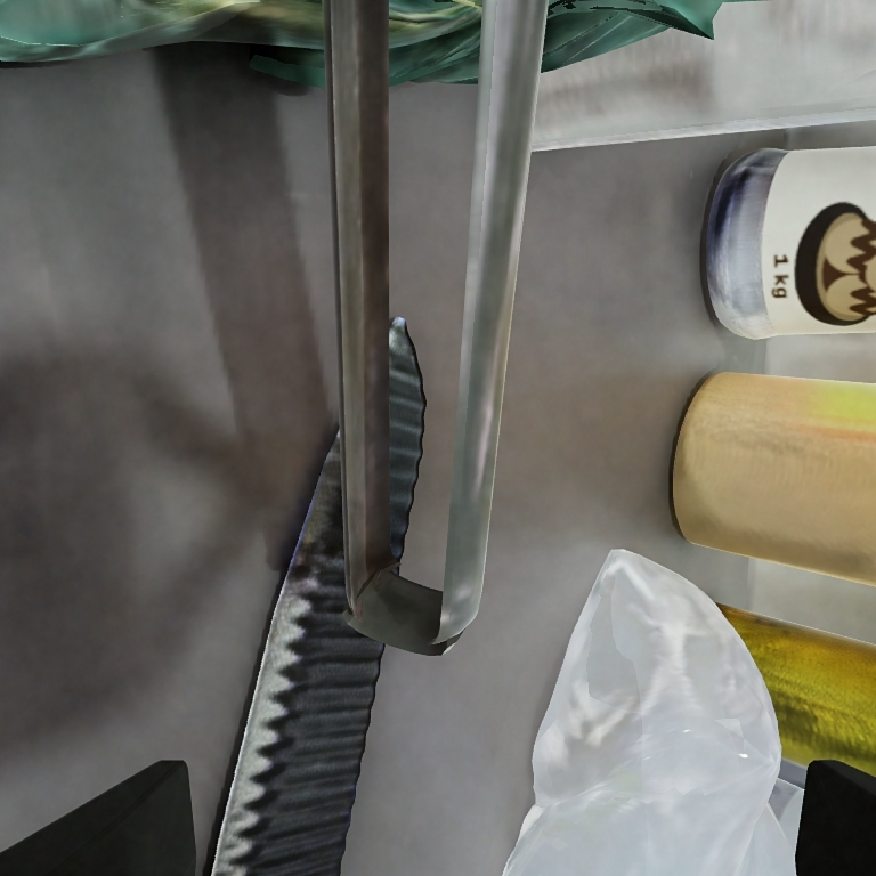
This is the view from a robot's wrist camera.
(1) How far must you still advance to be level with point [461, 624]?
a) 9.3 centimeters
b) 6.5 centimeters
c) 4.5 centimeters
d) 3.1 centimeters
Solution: b
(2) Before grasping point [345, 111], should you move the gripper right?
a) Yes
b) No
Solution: b
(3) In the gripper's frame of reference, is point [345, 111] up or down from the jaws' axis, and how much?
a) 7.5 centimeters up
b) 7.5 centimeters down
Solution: a
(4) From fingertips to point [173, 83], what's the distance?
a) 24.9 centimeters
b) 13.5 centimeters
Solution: b
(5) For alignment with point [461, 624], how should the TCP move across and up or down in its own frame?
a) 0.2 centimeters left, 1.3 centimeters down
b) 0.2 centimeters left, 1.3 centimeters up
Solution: a
